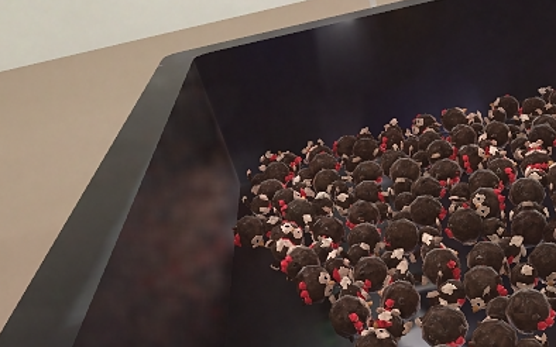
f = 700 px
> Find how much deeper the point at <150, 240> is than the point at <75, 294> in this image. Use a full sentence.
The depth of the point at <150, 240> exceeds that of the point at <75, 294> by 74 mm.
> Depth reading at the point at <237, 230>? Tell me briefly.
The depth at the point at <237, 230> is 497 mm.
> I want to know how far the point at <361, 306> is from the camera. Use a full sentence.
The distance from the camera to the point at <361, 306> is 373 mm.
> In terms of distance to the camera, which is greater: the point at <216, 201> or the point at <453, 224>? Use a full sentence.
As for the point at <216, 201> and the point at <453, 224>, the farther away is the point at <216, 201>.
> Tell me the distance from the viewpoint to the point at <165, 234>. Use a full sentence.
The z-distance from the camera to the point at <165, 234> is 364 mm.
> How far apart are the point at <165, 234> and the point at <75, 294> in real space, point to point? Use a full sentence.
The distance of the point at <165, 234> from the point at <75, 294> is about 103 mm.
